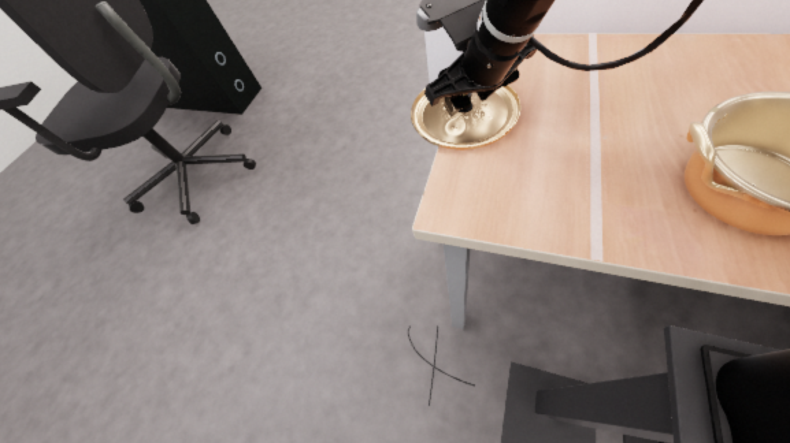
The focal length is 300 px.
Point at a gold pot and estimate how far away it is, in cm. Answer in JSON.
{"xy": [749, 149], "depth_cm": 37.3}
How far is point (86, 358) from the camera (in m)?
1.17
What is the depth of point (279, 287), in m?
1.20
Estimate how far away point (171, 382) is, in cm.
107.9
